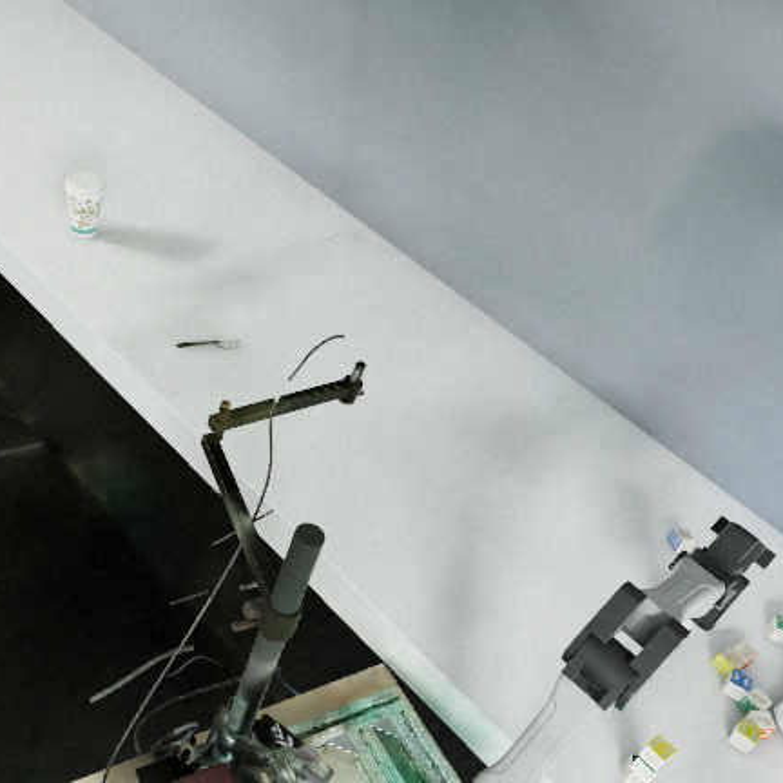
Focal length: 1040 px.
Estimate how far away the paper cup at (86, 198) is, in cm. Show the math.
Actual size ~ 13.5 cm
Endpoints: (86, 172), (86, 237)
Size in pixels = 237 - 172 = 65 px
Depth = focal length * actual size / size in pixels = 1040 * 13.5 / 65 = 216.0 cm
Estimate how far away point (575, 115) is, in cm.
192.0
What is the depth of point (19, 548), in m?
2.898
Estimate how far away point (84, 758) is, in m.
2.488
